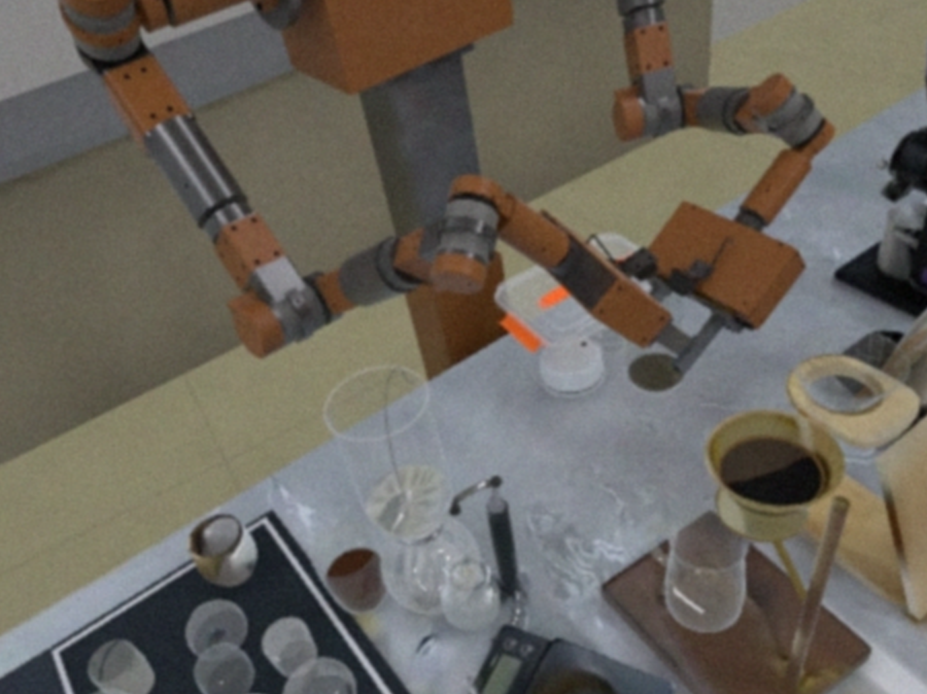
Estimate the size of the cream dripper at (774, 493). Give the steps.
True span ≈ 11.7 cm
Opposite edges: (774, 409), (774, 539)
Span in pixels = 539 − 409 = 130 px
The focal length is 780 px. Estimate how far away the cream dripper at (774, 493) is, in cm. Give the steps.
Depth = focal length × true span ÷ span in pixels = 780 × 11.7 ÷ 130 = 70.2 cm
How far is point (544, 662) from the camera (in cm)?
78.7
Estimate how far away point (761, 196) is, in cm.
87.1
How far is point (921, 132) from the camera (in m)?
1.00
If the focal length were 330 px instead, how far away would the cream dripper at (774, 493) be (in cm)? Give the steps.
Depth = focal length × true span ÷ span in pixels = 330 × 11.7 ÷ 130 = 29.7 cm
